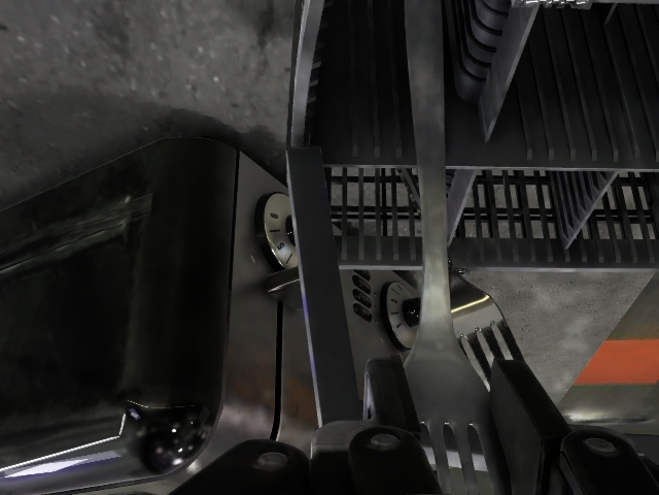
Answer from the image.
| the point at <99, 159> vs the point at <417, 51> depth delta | 0.223 m |
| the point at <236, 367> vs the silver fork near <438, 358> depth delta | 0.182 m |
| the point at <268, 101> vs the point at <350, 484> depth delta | 0.280 m |
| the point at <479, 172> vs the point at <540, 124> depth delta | 0.208 m |
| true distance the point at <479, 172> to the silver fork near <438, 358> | 0.300 m |
